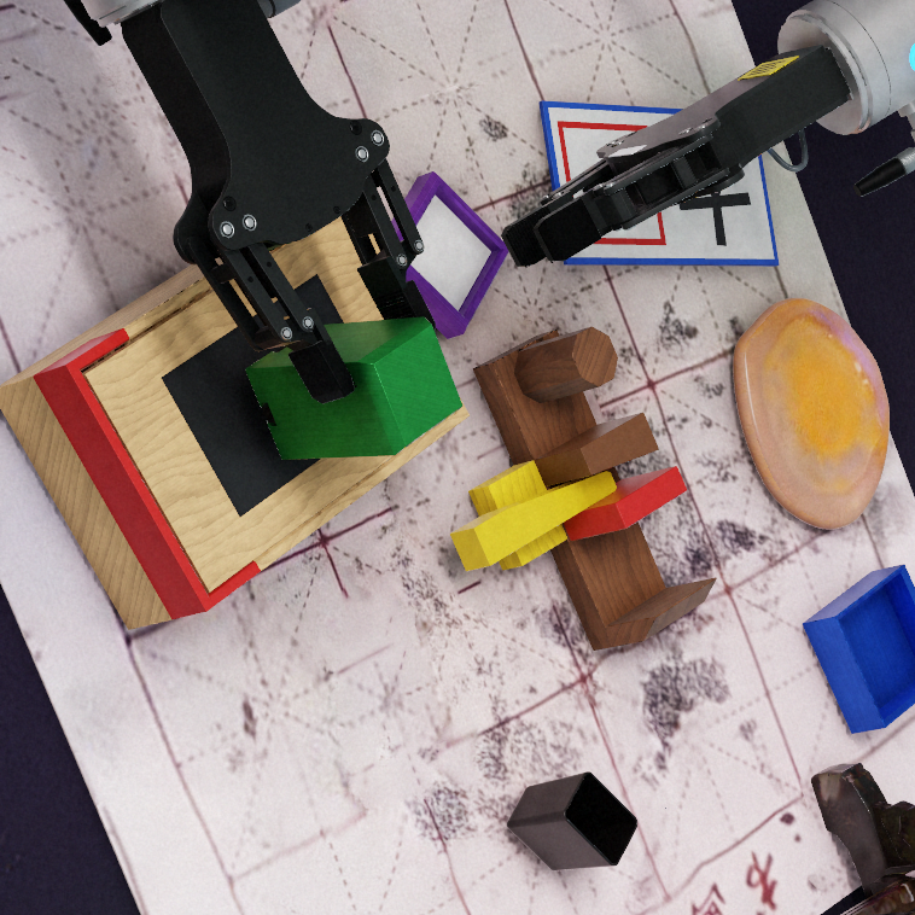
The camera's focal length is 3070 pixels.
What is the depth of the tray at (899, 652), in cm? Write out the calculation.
Real size ~ 6.4 cm
Edges: (850, 586), (906, 710)
Size in the image = sqrt((906 - 850)**2 + (710 - 586)**2) = 136 px
Distance from the camera = focal length * real size / size in the image = 3070 * 6.4 / 136 = 144.5 cm
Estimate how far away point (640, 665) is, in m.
1.351
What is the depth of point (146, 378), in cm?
112.6
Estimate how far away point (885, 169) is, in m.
1.287
